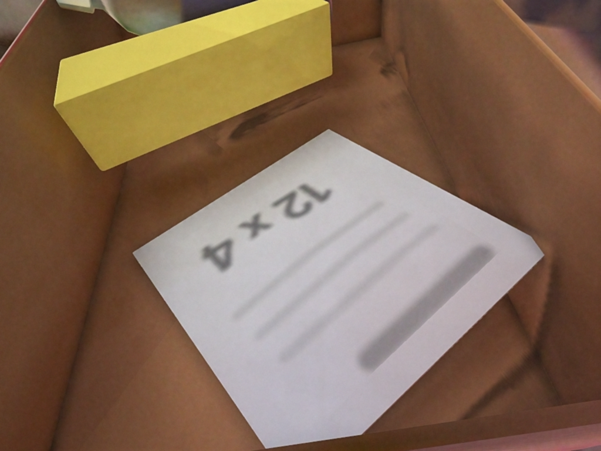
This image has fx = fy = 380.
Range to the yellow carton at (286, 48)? 0.220 m
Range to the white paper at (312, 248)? 0.188 m
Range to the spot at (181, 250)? 0.217 m
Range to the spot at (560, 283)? 0.141 m
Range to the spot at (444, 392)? 0.166 m
